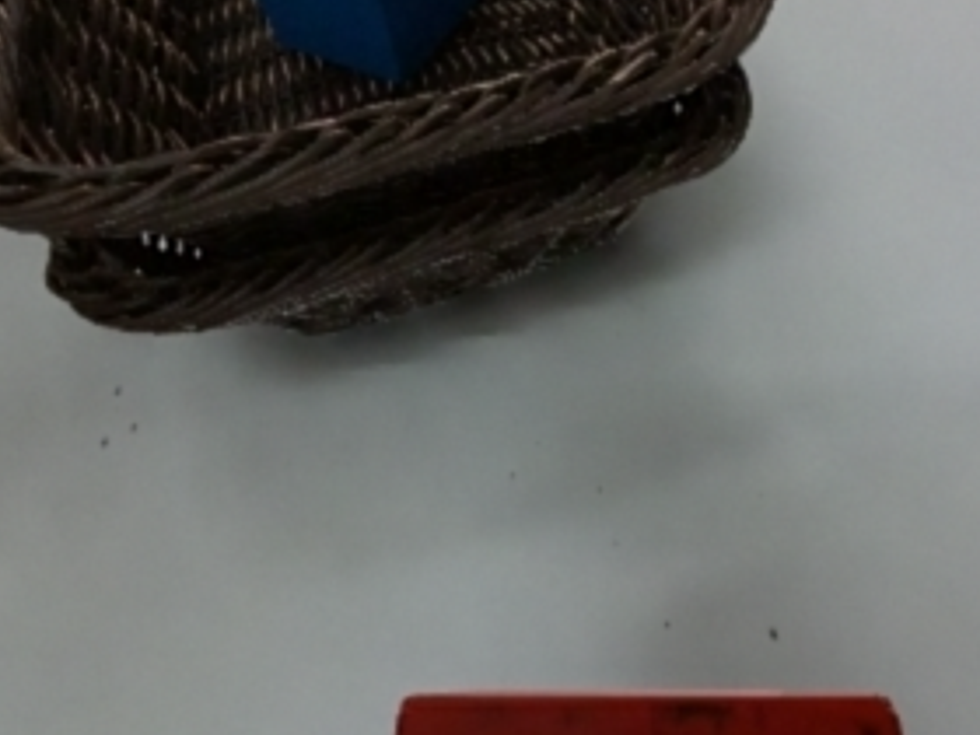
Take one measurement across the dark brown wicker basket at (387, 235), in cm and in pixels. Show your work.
Physical size ≈ 16.9 cm
Endpoints: (81, 315), (738, 144)
Size in pixels = √((738 - 81)² + (315 - 144)²) = 679 px
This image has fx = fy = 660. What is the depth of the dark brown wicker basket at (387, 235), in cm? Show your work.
Distance from the camera = focal length × physical size / size in pixels = 660 × 16.9 / 679 = 16.4 cm
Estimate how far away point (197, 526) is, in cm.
19.1
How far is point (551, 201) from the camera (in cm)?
17.3
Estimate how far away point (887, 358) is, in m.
0.22
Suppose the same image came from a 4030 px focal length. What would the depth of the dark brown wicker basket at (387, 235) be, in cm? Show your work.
Distance from the camera = focal length × physical size / size in pixels = 4030 × 16.9 / 679 = 100.3 cm
